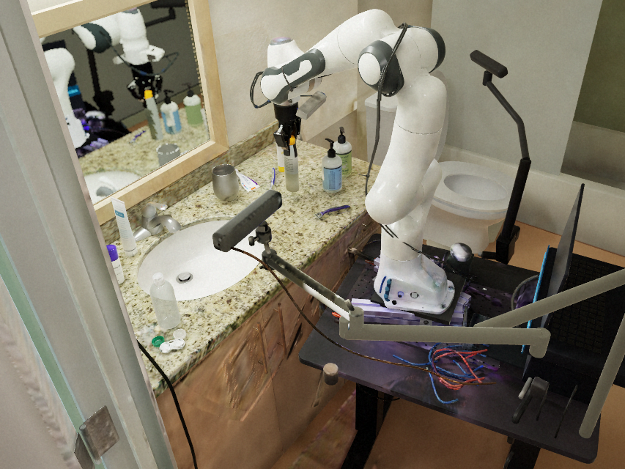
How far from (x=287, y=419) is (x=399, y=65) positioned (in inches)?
51.35

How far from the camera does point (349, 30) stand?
1.334 meters

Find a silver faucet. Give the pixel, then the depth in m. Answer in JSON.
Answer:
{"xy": [168, 221], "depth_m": 1.752}

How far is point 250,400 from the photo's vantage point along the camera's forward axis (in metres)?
1.779

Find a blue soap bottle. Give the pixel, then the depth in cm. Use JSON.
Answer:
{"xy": [335, 166], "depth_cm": 191.5}

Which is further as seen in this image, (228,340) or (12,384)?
(228,340)

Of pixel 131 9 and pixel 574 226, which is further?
pixel 131 9

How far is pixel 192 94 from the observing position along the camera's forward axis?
6.191 ft

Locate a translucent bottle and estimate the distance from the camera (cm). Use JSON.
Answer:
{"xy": [163, 301], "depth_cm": 143.4}

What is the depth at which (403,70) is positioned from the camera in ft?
4.080

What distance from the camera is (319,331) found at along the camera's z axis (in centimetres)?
106.8

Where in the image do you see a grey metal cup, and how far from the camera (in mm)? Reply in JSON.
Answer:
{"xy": [226, 180], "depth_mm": 1904}

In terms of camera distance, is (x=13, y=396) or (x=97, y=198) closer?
(x=13, y=396)

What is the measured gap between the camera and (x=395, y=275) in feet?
5.153

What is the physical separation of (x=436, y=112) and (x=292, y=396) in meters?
1.150

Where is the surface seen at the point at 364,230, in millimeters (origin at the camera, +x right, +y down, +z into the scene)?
(175, -13, 1955)

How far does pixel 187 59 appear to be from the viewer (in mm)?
1824

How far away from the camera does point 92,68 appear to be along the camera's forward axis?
156.9 cm

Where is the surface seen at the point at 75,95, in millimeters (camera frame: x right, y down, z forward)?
(-639, -374, 1554)

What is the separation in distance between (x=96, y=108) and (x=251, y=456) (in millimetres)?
1189
